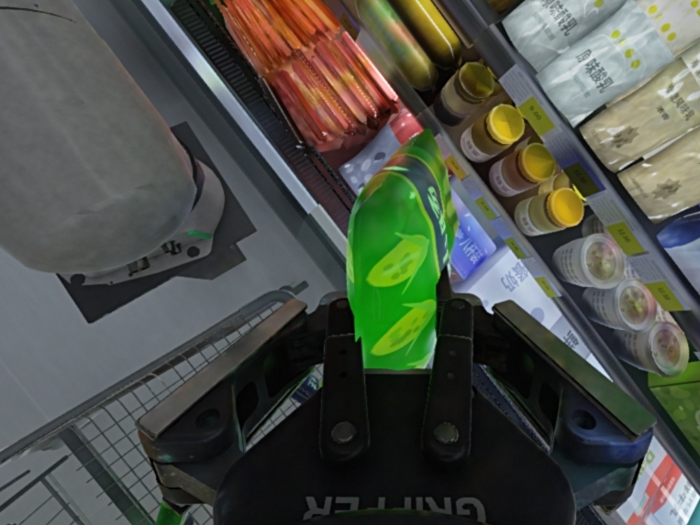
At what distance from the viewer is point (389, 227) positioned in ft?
0.402

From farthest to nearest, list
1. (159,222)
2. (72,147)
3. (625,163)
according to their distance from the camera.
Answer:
1. (625,163)
2. (159,222)
3. (72,147)

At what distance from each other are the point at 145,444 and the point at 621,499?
0.416 feet

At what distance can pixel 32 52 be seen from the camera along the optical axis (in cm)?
20.2

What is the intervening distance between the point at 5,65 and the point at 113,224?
88 mm

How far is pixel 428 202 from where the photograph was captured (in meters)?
0.156

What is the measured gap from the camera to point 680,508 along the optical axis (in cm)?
82.3

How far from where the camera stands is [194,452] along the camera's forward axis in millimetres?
110

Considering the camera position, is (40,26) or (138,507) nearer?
(40,26)

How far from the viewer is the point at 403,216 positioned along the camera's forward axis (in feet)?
0.432

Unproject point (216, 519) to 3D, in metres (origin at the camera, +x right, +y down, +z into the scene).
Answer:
(-0.026, 0.053, 0.095)

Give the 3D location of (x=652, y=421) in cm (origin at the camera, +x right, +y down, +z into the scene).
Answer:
(7.9, 3.9, 8.8)

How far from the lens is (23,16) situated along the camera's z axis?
20.5cm

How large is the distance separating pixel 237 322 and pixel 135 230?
791 millimetres

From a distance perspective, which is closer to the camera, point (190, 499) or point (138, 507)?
point (190, 499)

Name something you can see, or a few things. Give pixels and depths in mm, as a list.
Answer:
- green sausage bag (398, 196): 131 mm

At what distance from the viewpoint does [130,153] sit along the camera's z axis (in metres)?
0.216

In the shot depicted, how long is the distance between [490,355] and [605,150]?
0.410 m
